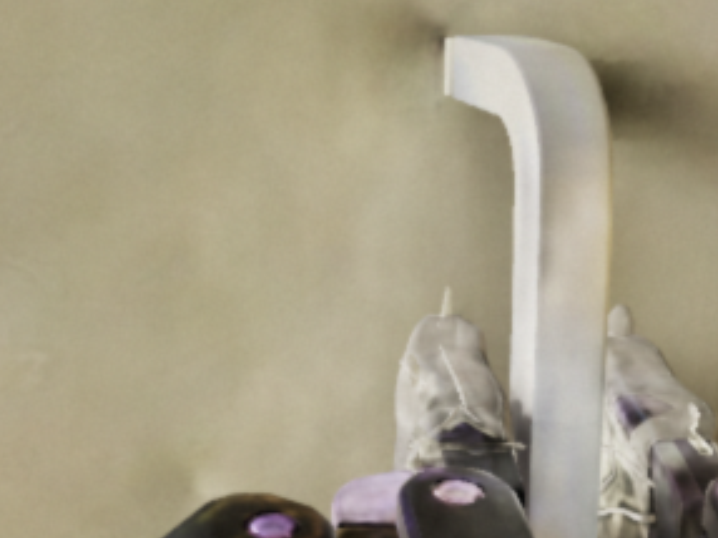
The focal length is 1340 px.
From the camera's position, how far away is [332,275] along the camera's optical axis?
0.579 feet

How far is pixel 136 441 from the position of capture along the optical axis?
0.17 metres

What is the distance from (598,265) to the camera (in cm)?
15.2

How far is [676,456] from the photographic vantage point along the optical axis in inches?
5.65

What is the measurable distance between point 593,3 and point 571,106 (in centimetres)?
3.2

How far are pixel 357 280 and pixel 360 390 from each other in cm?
1.5

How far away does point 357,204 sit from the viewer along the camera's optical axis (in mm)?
176

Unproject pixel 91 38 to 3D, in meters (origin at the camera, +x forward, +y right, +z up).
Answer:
(0.164, -0.032, 0.028)

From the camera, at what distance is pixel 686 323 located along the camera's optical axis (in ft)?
0.62

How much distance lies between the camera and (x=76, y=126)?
0.17m

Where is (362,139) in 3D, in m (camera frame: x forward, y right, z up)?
(0.174, 0.000, 0.016)

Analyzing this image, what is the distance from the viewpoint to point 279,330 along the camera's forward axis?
17.6 cm

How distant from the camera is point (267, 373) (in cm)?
17.7

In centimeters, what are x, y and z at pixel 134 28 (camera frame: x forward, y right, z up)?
(16.5, -2.7, 2.9)

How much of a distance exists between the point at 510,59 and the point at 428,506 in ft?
0.18
